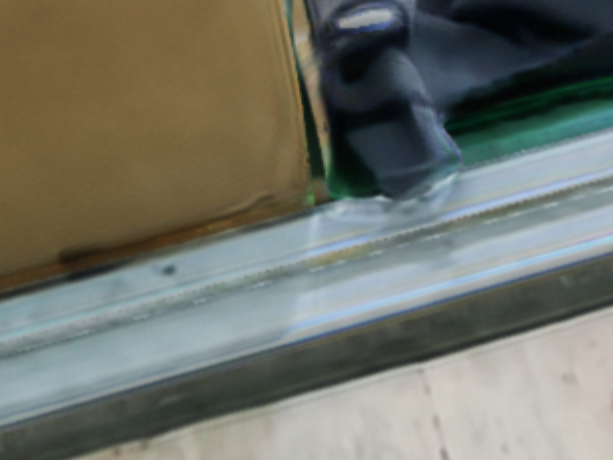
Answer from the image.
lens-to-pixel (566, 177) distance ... 36 cm
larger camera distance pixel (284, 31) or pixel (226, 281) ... pixel (226, 281)
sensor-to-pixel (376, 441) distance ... 35 cm
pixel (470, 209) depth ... 36 cm
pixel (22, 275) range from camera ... 37 cm
